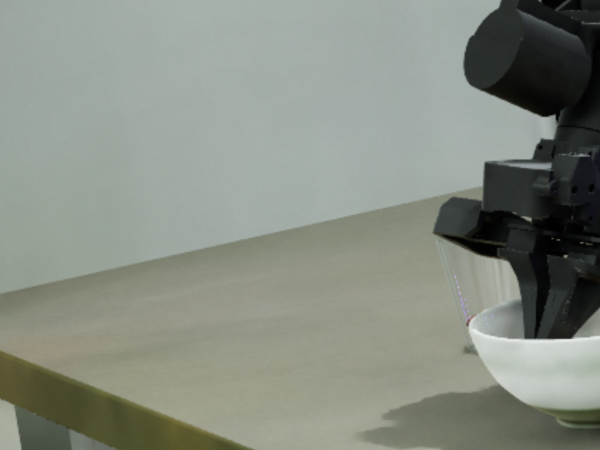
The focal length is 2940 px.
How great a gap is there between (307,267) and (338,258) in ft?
0.112

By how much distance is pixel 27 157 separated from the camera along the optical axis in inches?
130.26

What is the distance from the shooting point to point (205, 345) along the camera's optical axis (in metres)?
2.289

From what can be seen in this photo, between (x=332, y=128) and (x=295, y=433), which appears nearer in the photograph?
(x=295, y=433)

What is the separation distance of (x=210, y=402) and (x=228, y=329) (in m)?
0.243

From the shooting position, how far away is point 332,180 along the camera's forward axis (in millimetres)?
3481

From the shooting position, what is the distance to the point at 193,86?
11.122 ft

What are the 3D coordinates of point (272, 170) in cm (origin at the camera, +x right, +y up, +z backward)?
(-3.2, 6.4, -344.5)

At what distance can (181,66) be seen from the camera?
11.093ft

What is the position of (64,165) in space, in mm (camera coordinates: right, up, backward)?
(-266, 67, -3329)

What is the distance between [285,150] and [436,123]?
20.3 centimetres

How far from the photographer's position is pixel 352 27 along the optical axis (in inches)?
136.75

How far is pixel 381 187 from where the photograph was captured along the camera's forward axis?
11.516 feet

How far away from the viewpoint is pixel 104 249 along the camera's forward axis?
336.1cm

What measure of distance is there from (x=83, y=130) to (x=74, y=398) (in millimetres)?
1133

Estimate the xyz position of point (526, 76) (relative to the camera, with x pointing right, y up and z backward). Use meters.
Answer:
(0.144, 0.094, -1.869)

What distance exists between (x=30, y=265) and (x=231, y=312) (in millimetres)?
955

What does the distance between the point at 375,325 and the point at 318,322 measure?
0.059m

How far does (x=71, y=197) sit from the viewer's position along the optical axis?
3.337m
